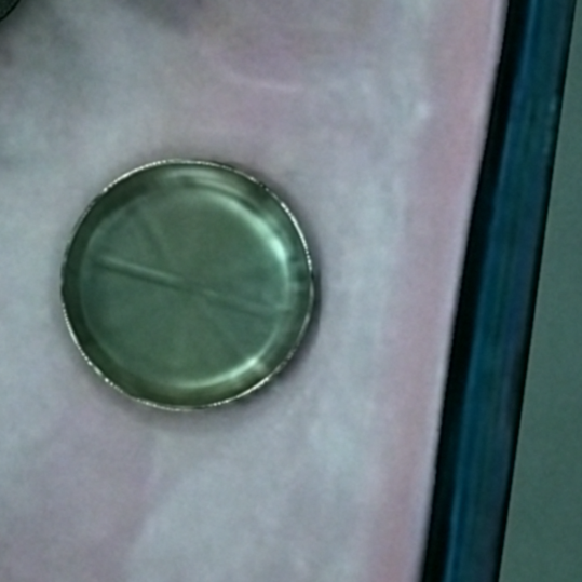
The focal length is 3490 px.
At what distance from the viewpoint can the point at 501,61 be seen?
6.371 ft

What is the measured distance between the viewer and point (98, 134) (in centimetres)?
193.6

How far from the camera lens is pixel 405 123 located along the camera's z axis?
6.348 ft

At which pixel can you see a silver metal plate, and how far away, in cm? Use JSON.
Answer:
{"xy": [211, 239], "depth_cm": 192.9}

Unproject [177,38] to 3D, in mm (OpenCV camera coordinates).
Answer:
(-63, -141, 1943)

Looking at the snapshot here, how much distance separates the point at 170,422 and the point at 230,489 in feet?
0.16

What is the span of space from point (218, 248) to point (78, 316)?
0.283ft

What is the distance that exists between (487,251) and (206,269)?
0.513 ft

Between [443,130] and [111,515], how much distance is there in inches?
11.04

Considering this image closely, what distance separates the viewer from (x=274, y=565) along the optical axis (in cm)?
190.8

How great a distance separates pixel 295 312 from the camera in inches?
75.59

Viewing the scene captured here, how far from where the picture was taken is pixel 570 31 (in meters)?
1.96

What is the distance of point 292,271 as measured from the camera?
1925mm

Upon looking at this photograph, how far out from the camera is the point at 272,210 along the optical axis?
1.93 meters

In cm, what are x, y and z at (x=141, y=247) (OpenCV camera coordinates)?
(-8.2, -2.4, 192.8)
